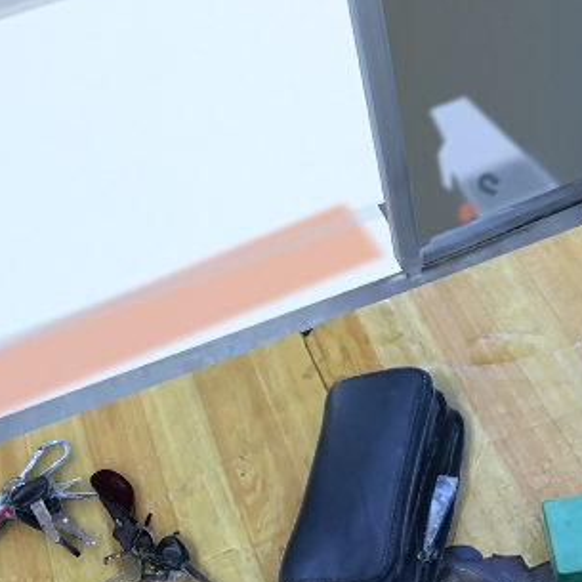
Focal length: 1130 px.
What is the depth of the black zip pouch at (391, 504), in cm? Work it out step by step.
True size ≈ 11.8 cm
Endpoints: (307, 481), (451, 521)
Size in pixels = sqrt((451 - 307)^2 + (521 - 481)^2) = 149 px
Depth = focal length * true size / size in pixels = 1130 * 11.8 / 149 = 89.5 cm
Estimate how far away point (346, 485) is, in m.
0.870
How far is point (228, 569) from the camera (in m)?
0.899
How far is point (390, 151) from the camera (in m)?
2.118
